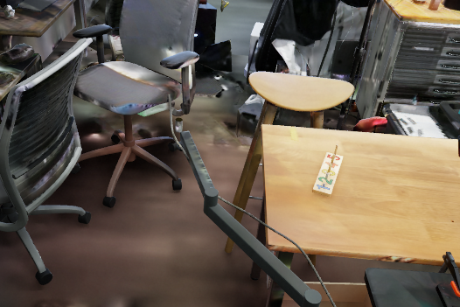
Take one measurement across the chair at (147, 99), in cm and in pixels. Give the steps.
Physical size: about 56.2 cm
Endpoints: (82, 99), (193, 100)
Apparent size = sqrt((193 - 82)^2 + (100 - 99)^2) = 111 px
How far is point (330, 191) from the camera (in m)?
1.280
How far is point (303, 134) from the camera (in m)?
1.556
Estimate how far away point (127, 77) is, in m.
2.310
